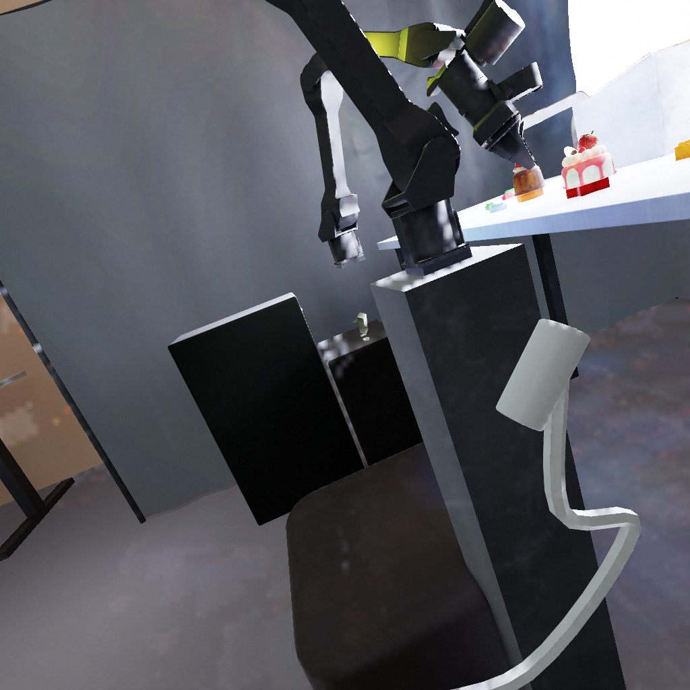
Need depth of the strawberry cake @ column 591, row 168 from the camera. Give it in inches.
22.0
Please compute the straight-line distance between the strawberry cake @ column 591, row 168 and the chocolate cake @ column 527, row 177. Give it in inches.
10.6
How far away does the chocolate cake @ column 527, row 177 sit from the point where this was shot in inches?
31.8
Tell me the distance between the spot at column 413, row 303 and the spot at column 460, row 347. Give it in inches.
2.9
Depth of the spot at column 561, row 393 from the viewer in inches?
4.3
The spot at column 413, row 303 is less than 9 inches from camera, true?
no
Quick one: depth of the spot at column 648, row 78 in inches?
26.4
